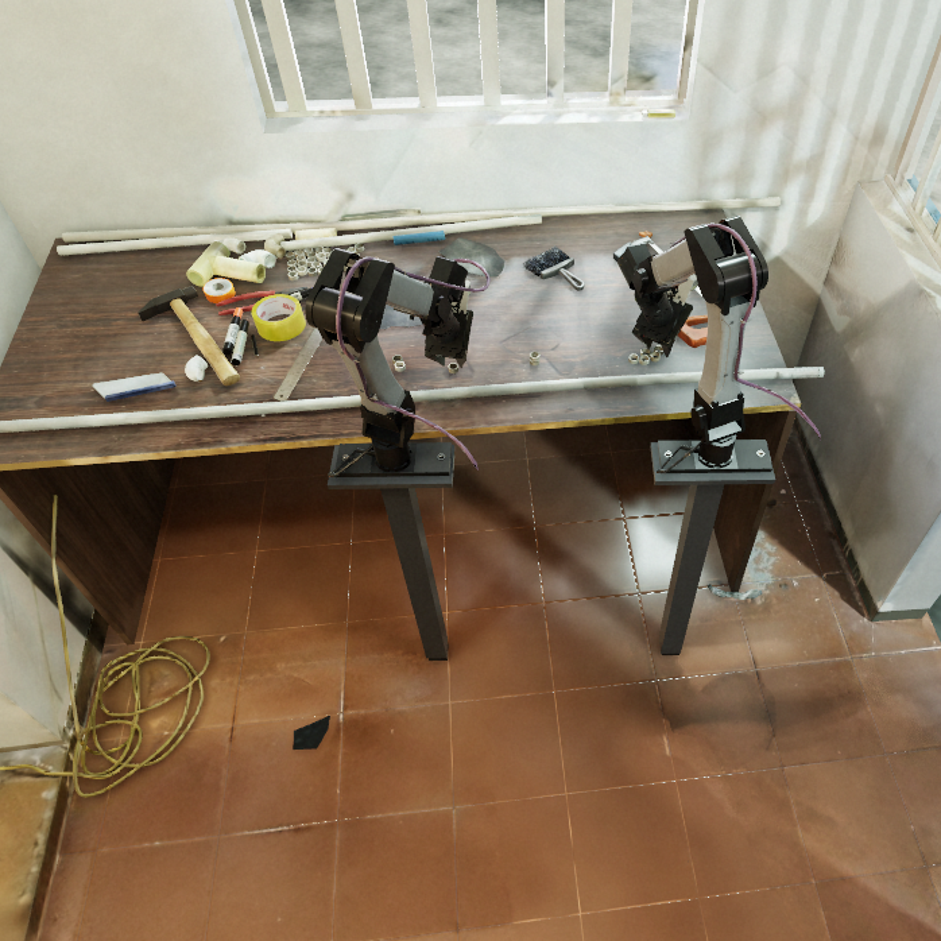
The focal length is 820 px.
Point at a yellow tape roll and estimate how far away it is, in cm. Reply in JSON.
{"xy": [287, 324], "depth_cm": 172.2}
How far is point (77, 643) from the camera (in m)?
1.99
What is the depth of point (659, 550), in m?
2.34
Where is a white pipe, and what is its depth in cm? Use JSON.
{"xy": [720, 205], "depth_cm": 207.3}
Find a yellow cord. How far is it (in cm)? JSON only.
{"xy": [135, 686], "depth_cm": 202.6}
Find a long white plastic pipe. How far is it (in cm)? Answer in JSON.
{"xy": [200, 413], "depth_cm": 158.9}
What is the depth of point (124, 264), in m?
1.89
